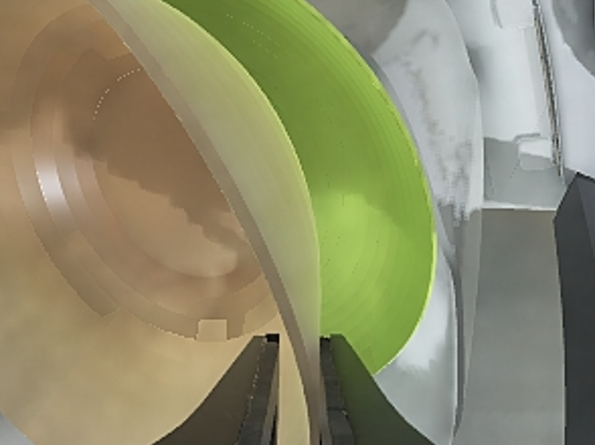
camera to the surface at 225,348 distance pls
Report lengths in centimeters. Number only. Answer: 16.3
camera to the surface at 525,276 distance pls
Report lengths in centimeters. Number only. Answer: 69.6
camera to the beige bowl located at 134,150 distance pls
Report lengths in centimeters. Number only. Answer: 16.4
